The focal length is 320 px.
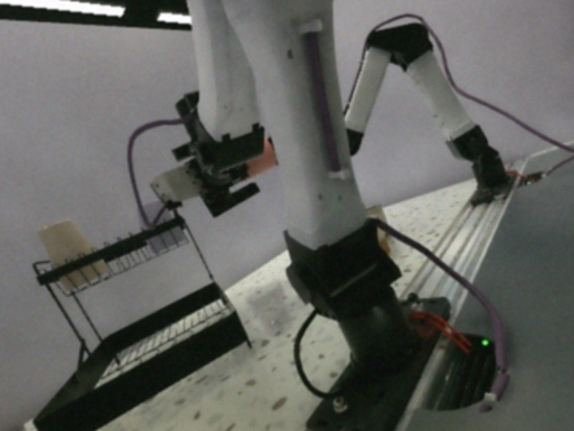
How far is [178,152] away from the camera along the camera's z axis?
0.581m

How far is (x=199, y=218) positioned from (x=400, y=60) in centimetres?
75.5

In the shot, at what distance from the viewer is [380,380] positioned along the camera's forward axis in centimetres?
26.8

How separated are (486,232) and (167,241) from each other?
620mm

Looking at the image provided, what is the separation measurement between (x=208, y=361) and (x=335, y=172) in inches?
14.26

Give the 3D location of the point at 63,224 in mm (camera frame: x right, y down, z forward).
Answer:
(-436, 19, 650)

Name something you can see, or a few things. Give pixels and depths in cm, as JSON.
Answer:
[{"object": "black dish rack", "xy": [82, 419], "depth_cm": 41.3}, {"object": "clear cup", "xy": [272, 310], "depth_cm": 49.3}]

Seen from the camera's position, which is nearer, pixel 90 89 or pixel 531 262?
pixel 531 262

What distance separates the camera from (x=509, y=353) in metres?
0.244

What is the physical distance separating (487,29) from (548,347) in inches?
37.85

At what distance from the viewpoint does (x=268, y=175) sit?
135.3 centimetres

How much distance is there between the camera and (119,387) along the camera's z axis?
16.84 inches

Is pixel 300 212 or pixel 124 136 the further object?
pixel 124 136

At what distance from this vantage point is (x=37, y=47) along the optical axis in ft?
3.048

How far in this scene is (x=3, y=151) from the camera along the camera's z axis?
0.815 metres

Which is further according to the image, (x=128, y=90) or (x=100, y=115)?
(x=128, y=90)

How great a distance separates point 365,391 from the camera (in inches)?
10.41

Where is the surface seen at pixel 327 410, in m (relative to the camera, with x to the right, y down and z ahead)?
(0.035, 0.167, 0.263)
